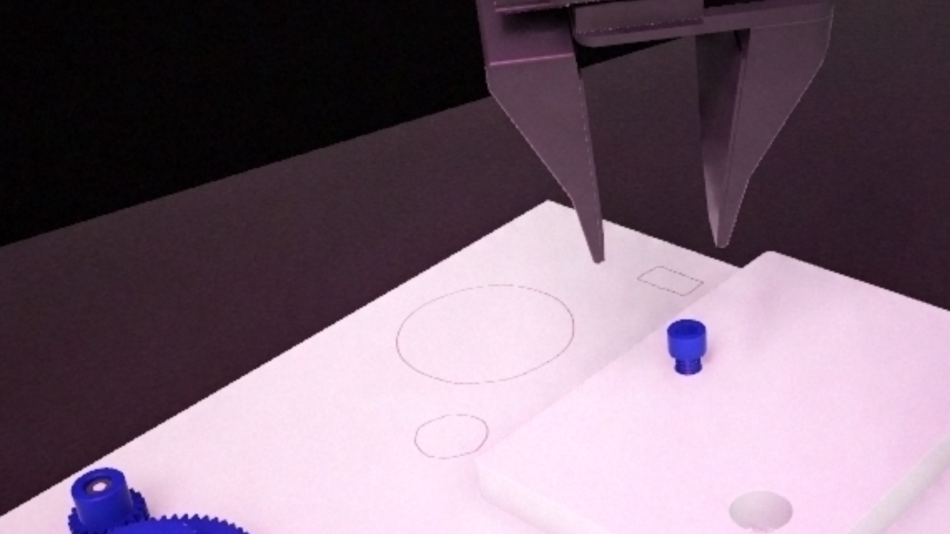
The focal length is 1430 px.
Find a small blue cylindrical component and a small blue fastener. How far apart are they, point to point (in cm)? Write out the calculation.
Small blue cylindrical component: pixel (97, 506), depth ≈ 40.7 cm
Small blue fastener: pixel (681, 335), depth ≈ 44.3 cm
Gap across the image ≈ 17.5 cm
Depth gap = 44.3 − 40.7 = 3.6 cm
Total distance = √(gap across the image² + depth gap²) = √(17.5² + 3.6²) = 17.9 cm
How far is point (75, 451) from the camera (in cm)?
47.3
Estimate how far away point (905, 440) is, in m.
0.41
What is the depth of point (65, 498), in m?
0.44
